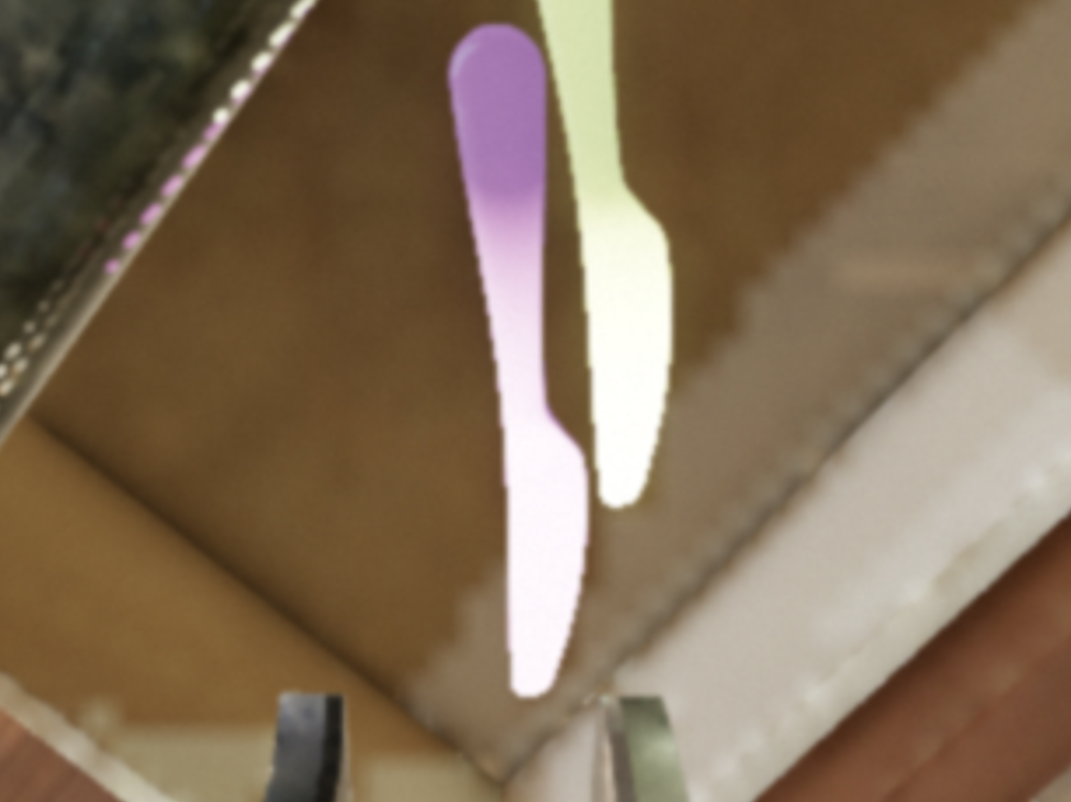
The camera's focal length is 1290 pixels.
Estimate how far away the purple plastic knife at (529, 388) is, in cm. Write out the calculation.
Real size ≈ 16.5 cm
Endpoints: (491, 24), (558, 664)
Apparent size = √((558 - 491)² + (664 - 24)²) = 643 px
Depth = focal length · real size / apparent size = 1290 · 16.5 / 643 = 33.1 cm
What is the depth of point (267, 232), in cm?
32.6
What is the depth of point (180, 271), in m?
0.33
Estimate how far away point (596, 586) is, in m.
0.34
